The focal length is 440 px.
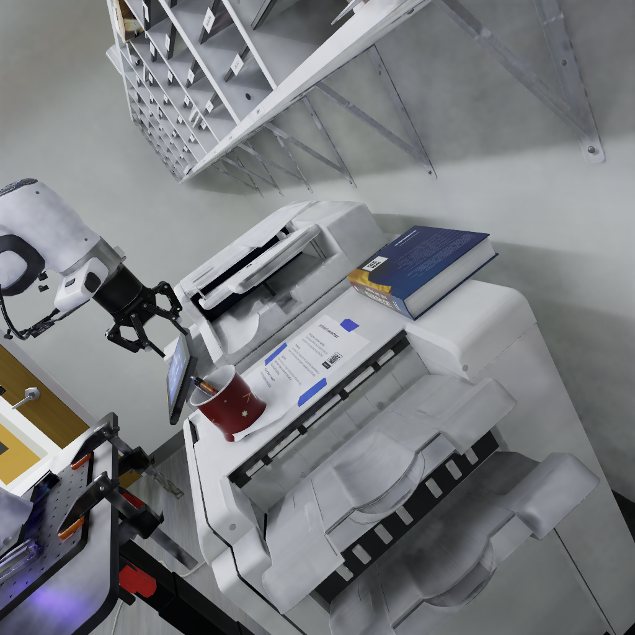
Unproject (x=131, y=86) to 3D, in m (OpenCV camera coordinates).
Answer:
(-0.748, -0.930, 1.771)

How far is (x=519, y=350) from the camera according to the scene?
0.654 meters

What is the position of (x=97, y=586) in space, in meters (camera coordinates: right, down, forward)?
(-0.273, 0.334, 0.546)

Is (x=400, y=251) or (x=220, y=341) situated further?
(x=220, y=341)

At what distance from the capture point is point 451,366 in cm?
65.8

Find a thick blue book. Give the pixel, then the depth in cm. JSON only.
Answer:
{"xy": [413, 263], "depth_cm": 78.7}

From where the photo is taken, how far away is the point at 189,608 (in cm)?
86.7

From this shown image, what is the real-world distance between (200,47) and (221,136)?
0.950ft

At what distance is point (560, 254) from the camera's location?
798 millimetres

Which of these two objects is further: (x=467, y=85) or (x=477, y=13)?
(x=467, y=85)

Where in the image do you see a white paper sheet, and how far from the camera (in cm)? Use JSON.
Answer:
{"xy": [304, 358], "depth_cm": 83.0}

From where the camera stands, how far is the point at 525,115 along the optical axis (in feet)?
2.190

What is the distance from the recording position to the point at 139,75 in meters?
1.355

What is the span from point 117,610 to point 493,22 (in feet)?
8.591

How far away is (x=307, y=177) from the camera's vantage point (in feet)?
5.368

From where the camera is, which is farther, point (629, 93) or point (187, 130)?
point (187, 130)

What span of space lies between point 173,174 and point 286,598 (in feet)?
8.180

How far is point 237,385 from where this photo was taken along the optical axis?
2.340 ft

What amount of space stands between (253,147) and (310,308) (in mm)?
1258
